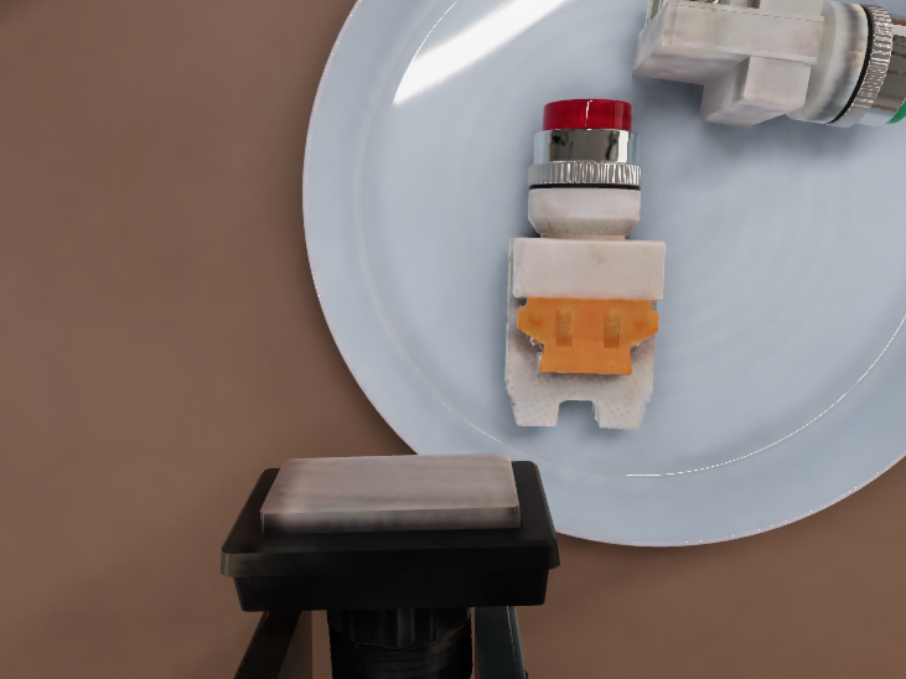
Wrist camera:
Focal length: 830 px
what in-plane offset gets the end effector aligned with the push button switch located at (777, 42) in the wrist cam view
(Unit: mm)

right by 83 millimeters, up by 120 millimeters

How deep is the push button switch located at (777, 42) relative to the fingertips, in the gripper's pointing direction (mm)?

48 millimeters

